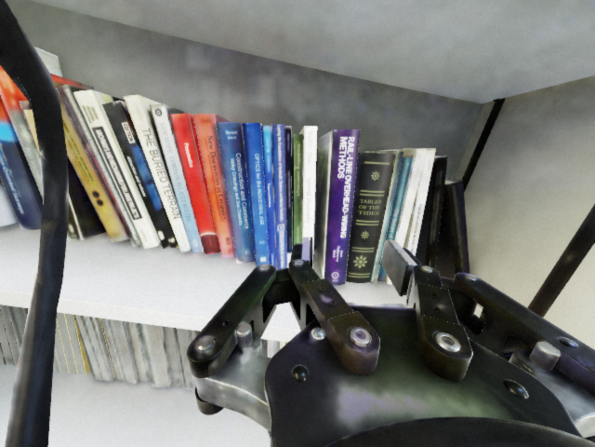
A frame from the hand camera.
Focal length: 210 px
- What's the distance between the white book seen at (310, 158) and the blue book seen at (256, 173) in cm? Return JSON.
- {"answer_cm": 8}
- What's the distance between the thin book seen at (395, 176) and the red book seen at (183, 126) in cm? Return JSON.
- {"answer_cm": 33}
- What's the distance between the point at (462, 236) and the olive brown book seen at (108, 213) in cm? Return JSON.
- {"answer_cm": 60}
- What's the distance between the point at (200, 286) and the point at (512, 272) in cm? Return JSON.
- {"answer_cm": 49}
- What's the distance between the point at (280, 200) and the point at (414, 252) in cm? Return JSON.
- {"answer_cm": 26}
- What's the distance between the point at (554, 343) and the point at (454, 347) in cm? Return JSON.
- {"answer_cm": 4}
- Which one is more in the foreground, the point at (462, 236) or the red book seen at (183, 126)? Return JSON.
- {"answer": "red book seen at (183, 126)"}
